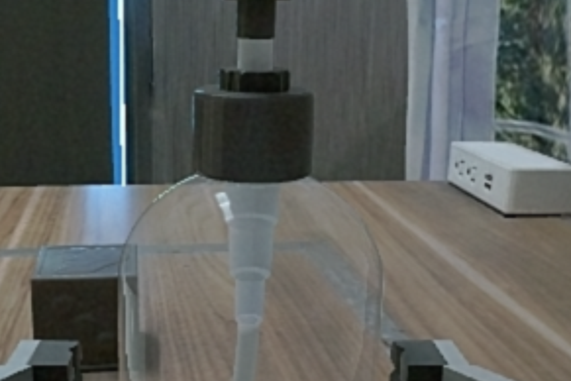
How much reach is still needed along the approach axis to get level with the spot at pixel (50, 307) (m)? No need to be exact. The spot at pixel (50, 307): 0.19 metres.
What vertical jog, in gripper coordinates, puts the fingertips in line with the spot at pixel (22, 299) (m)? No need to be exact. In the end effector's frame, the vertical correction needed to align with the spot at pixel (22, 299) is 0.10 metres down.
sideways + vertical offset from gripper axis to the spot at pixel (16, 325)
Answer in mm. Move the gripper 129 millimetres left and 96 millimetres down.
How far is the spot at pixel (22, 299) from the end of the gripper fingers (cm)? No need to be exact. It measures 34 centimetres.
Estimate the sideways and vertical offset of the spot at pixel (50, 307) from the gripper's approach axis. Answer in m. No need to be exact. Aligning the claw with the spot at pixel (50, 307) in the end effector's frame takes 0.09 metres left and 0.06 metres down.
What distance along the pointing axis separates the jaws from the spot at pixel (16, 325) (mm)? 256 millimetres ahead.
